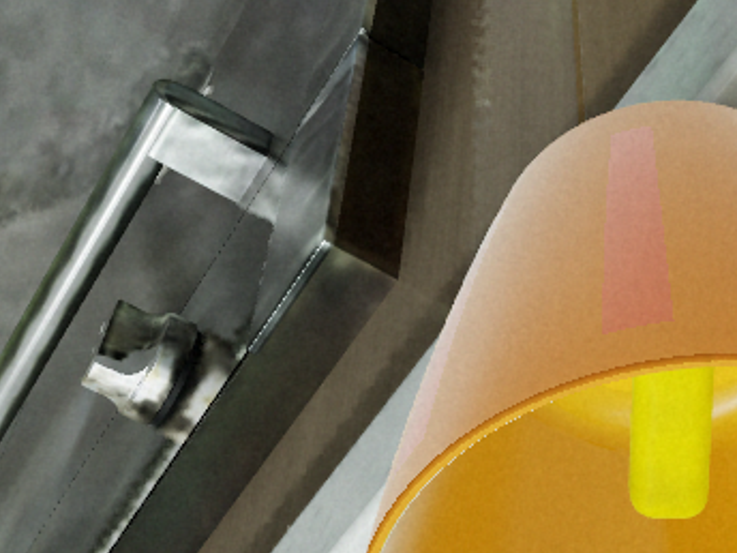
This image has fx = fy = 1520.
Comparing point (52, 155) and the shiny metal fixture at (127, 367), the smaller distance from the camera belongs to the shiny metal fixture at (127, 367).
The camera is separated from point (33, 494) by 0.74 m.
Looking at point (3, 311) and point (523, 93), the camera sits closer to point (523, 93).
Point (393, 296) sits 0.40 m from the camera.
